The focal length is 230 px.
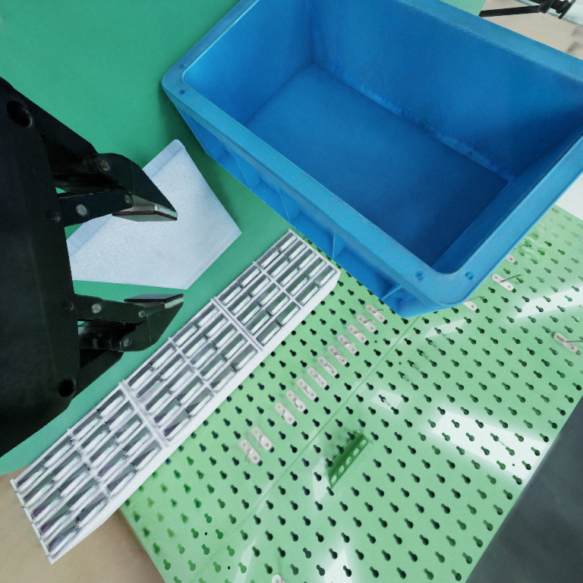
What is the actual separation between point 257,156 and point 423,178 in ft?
0.706

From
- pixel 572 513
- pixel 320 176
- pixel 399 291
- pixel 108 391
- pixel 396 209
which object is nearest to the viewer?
pixel 399 291

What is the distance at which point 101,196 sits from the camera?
0.300 feet

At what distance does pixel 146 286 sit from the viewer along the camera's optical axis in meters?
0.474

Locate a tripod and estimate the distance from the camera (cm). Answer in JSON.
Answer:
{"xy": [562, 5], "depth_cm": 85.5}

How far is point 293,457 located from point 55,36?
2.965 feet

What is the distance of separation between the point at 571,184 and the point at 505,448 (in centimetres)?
85.7

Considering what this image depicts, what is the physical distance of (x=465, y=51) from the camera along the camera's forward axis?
8.94 inches

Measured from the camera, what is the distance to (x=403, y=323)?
0.812 m

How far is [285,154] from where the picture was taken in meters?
0.338

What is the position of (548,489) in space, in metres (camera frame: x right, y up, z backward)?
(0.796, -0.613, -0.727)

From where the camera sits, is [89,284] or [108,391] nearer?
[89,284]

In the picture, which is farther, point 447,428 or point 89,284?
point 447,428

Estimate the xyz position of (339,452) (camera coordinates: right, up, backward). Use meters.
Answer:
(0.145, -0.486, -0.707)

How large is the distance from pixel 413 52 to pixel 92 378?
15.77 inches

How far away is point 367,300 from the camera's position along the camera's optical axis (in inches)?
33.15

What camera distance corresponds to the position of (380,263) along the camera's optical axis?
7.59 inches

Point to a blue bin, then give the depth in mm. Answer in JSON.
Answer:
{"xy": [421, 116], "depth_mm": 301}

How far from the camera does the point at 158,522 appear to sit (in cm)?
67.8

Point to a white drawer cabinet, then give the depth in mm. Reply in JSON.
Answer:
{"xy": [190, 388], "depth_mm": 637}
